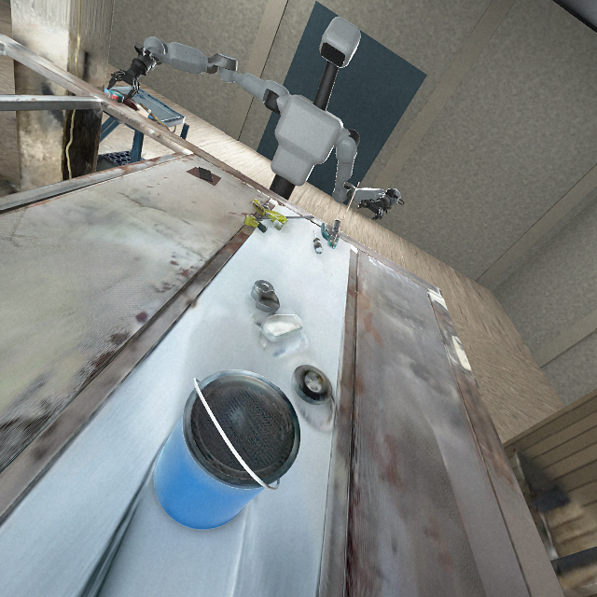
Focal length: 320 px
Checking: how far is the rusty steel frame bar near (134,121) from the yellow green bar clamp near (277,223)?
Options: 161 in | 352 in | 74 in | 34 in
34 in
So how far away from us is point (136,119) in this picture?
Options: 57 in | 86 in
57 in
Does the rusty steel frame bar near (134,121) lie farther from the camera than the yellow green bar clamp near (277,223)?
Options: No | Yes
Yes
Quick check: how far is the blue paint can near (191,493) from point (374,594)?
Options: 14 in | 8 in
14 in
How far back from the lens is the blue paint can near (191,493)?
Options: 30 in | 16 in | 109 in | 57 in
16 in
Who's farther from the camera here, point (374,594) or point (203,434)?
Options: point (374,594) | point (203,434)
point (374,594)
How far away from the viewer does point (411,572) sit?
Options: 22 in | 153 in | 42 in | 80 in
22 in
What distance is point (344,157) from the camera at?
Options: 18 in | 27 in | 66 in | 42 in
66 in
